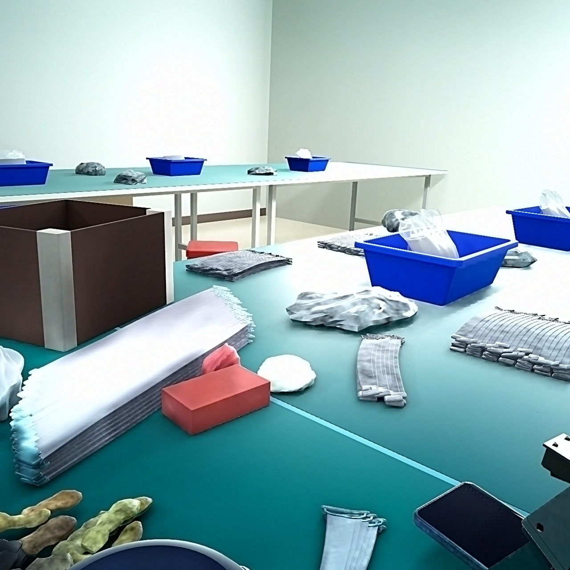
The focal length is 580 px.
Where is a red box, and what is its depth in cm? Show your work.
Pixel: (247, 387)
Endpoints: (165, 415), (270, 381)
Apparent span = √((270 - 165)² + (415 - 381)²) = 110 px
Actual span ≈ 13.8 cm
Distance = focal length × actual span / apparent span = 580 × 13.8 / 110 = 72.8 cm
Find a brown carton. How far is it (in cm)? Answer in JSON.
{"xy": [75, 300], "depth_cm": 90.5}
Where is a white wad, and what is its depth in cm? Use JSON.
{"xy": [281, 373], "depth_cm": 79.5}
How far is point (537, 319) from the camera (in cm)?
109.2
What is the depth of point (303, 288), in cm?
131.5
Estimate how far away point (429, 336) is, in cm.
104.0
